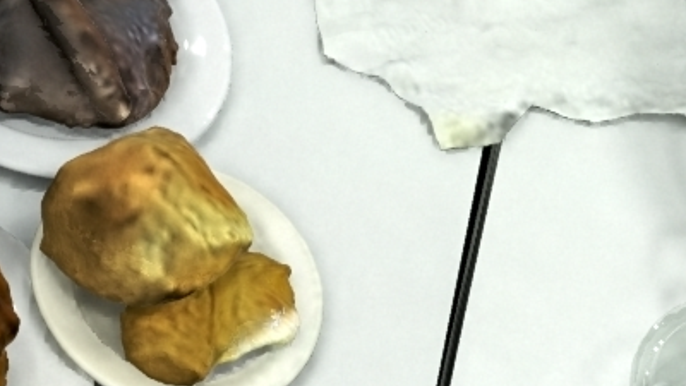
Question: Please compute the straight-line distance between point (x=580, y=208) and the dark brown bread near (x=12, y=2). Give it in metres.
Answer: ~0.32 metres

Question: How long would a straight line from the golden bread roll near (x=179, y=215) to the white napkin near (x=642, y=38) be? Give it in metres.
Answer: ~0.36 metres

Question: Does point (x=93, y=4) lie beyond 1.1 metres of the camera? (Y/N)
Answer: Y

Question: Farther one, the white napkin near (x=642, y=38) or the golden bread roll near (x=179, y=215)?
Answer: The white napkin

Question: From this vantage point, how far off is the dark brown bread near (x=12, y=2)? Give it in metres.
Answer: ~1.41 metres

